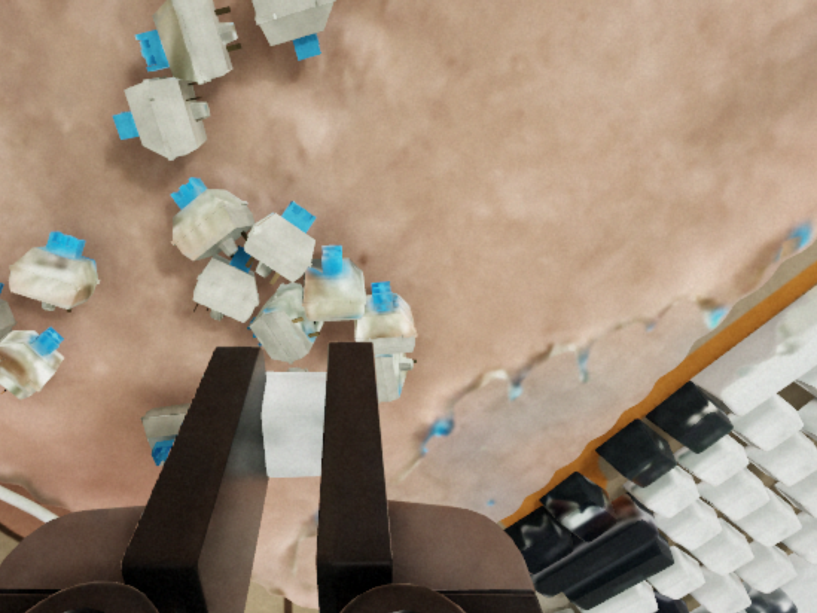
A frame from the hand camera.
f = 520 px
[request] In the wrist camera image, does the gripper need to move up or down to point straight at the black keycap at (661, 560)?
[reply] Down.
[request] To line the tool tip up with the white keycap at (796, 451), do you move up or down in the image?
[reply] Down.
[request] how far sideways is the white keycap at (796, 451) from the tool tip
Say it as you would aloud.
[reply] Right by fourteen centimetres.
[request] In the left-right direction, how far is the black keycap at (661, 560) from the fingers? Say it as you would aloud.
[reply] Right by eleven centimetres.
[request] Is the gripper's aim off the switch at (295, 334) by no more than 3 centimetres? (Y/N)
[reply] Y.
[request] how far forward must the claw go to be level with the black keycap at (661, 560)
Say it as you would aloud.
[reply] Five centimetres.
